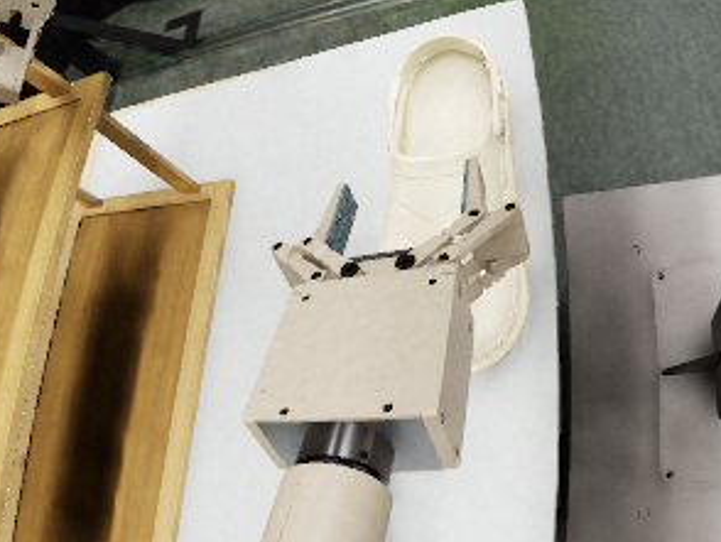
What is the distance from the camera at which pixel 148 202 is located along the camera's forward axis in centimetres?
62.5

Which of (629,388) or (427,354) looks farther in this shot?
(629,388)

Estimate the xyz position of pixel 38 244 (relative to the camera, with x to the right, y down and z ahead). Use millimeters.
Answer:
(-217, -15, 387)

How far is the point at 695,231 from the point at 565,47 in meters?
0.654

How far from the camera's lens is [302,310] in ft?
0.948

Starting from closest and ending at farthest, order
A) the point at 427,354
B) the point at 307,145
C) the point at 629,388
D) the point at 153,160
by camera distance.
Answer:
the point at 427,354
the point at 153,160
the point at 307,145
the point at 629,388

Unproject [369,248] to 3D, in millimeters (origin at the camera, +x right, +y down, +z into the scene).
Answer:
(7, -18, 514)

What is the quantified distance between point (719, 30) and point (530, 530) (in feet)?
3.748

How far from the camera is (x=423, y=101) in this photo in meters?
0.498

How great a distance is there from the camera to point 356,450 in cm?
22.5

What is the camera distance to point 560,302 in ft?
3.500

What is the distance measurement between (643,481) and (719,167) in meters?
0.643

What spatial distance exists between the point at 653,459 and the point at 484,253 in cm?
49.5

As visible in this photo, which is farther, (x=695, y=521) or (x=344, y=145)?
(x=695, y=521)

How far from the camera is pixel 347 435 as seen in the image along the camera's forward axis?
0.750 feet

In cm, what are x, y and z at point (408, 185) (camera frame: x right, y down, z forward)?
(3.2, -5.7, 42.0)

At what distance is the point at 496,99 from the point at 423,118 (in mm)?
75

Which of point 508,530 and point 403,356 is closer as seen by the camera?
point 403,356

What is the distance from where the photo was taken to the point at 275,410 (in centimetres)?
24.6

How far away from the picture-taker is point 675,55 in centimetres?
111.9

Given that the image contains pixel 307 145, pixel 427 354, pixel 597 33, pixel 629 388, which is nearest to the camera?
pixel 427 354

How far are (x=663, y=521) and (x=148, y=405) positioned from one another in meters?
0.566

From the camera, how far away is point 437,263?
0.945 feet
